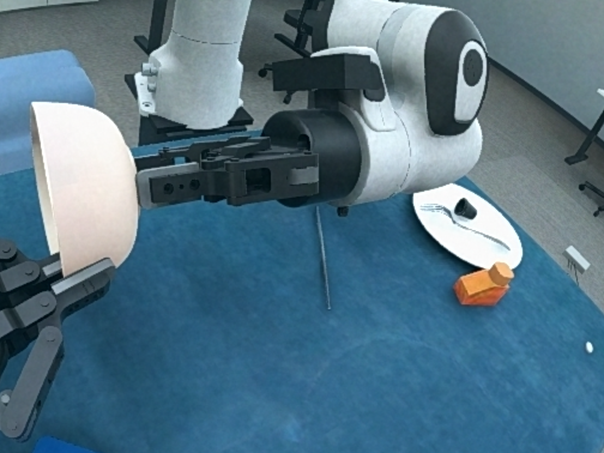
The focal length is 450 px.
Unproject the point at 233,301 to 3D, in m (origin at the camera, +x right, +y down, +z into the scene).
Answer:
(-0.072, 0.078, 0.461)

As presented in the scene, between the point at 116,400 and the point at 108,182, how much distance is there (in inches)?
8.77

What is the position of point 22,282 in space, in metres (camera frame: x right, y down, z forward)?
(-0.142, 0.026, 0.196)

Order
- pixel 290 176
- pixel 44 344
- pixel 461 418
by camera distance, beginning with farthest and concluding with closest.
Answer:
pixel 461 418, pixel 290 176, pixel 44 344

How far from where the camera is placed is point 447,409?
0.431 m

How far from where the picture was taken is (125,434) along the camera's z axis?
1.055ft

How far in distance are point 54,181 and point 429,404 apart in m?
0.405

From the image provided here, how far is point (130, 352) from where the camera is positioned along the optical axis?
38.0cm

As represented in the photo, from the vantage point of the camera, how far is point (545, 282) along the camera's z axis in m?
0.665

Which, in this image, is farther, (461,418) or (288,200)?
(461,418)

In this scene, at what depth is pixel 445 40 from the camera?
324mm

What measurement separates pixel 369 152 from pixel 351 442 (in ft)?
0.841

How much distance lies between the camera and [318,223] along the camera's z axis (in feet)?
1.934

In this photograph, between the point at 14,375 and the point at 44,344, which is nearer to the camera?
the point at 44,344

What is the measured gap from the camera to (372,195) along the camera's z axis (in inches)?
14.04

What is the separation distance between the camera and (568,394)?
49.3cm
